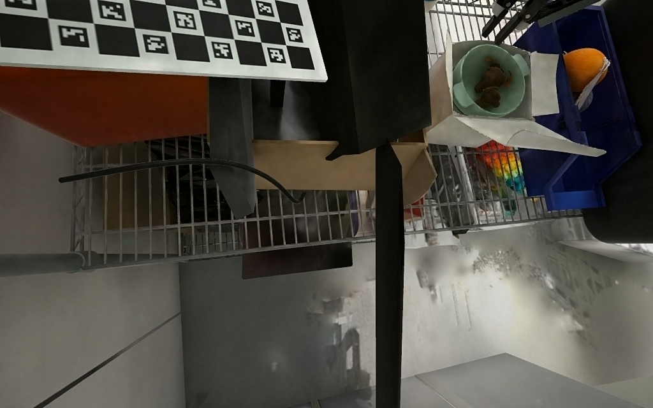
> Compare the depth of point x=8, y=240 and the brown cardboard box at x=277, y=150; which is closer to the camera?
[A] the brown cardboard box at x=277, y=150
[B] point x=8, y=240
A
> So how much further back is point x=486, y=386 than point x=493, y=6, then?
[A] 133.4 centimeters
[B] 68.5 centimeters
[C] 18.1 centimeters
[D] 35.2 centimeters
B
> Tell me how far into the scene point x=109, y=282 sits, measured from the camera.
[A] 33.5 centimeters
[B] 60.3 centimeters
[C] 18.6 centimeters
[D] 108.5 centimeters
B
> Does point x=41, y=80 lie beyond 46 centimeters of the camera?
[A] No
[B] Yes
A
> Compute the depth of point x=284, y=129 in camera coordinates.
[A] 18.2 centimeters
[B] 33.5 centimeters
B
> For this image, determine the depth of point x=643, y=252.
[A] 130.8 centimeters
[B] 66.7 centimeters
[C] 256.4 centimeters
A
